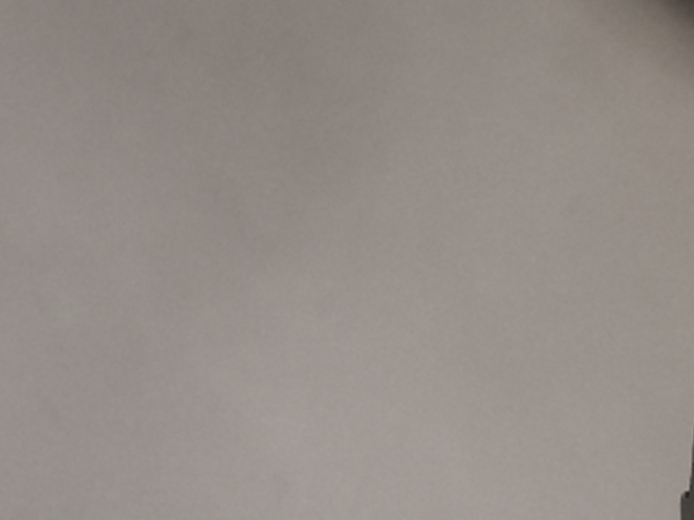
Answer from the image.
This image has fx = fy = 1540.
[request] Estimate the distance from the camera to the spot at [243, 516]. (in mm)
[reply] around 240 millimetres
[request] distance camera the spot at [71, 371]
(in mm)
[reply] around 237 millimetres
[request] How far do you reckon the spot at [688, 181] is from the spot at [71, 371] in mm?
[reply] around 96 millimetres
[request] Find out if the spot at [111, 23] is farther than 140 millimetres from the camera
Answer yes or no.
[reply] yes
